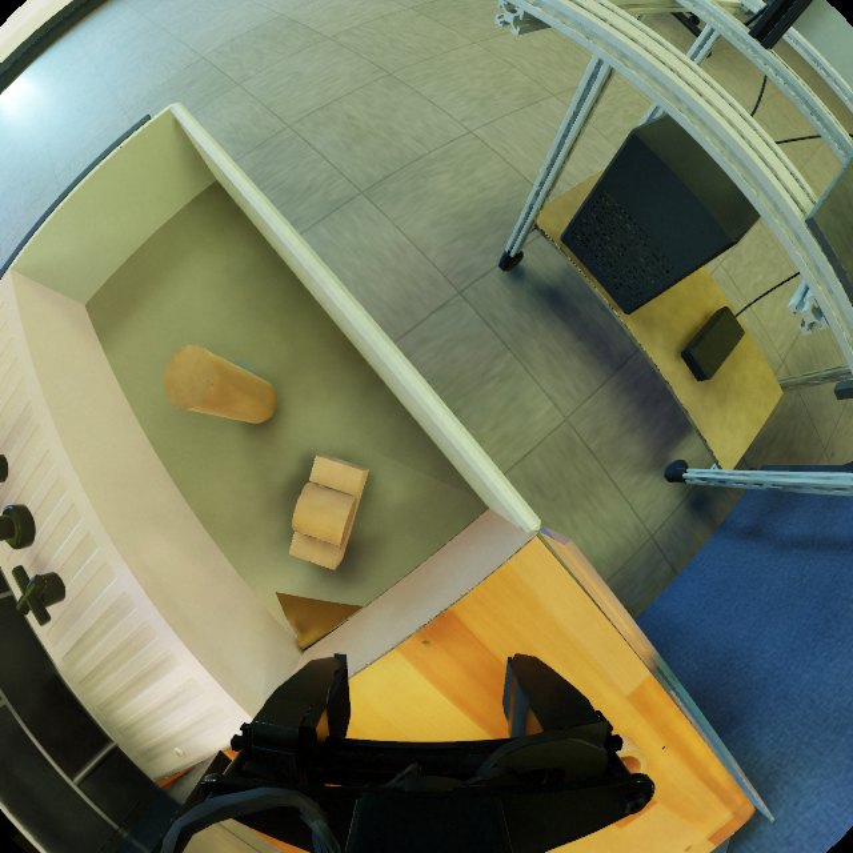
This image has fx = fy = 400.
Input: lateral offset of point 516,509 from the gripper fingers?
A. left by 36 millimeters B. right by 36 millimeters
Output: B
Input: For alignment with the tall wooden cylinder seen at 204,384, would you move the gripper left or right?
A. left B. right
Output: A
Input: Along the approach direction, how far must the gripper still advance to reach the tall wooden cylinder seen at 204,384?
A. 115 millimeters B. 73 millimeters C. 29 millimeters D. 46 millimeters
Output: C
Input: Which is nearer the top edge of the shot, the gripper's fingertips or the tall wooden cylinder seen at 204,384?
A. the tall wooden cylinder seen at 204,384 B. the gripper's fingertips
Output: A
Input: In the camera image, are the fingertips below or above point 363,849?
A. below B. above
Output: B
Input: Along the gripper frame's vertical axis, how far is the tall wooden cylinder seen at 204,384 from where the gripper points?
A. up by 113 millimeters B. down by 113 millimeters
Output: A
